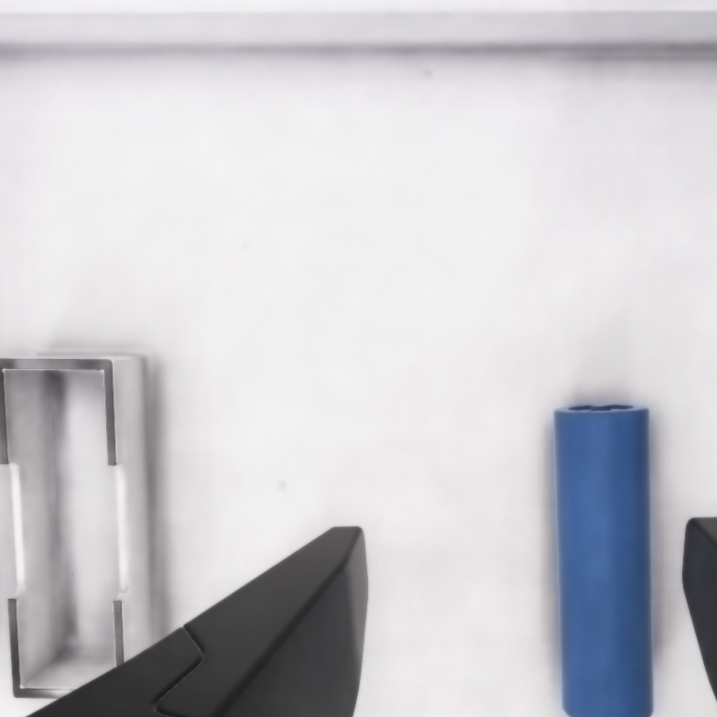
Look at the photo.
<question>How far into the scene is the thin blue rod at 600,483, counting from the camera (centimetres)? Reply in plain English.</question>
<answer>The camera sees the thin blue rod at 600,483 at a depth of 11.8 cm.</answer>
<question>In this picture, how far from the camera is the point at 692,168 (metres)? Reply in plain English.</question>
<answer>From the lens, the point at 692,168 is about 0.129 m away.</answer>
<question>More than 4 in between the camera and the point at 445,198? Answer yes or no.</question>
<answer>yes</answer>
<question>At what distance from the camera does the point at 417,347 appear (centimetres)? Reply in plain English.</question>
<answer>The z-distance from the camera to the point at 417,347 is 13.6 cm.</answer>
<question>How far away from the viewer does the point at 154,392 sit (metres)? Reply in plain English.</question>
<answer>The point at 154,392 is at a depth of 0.142 m.</answer>
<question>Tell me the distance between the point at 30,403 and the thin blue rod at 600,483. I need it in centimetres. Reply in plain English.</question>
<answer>distance from the point at 30,403 to the thin blue rod at 600,483 is roughly 9.1 cm</answer>
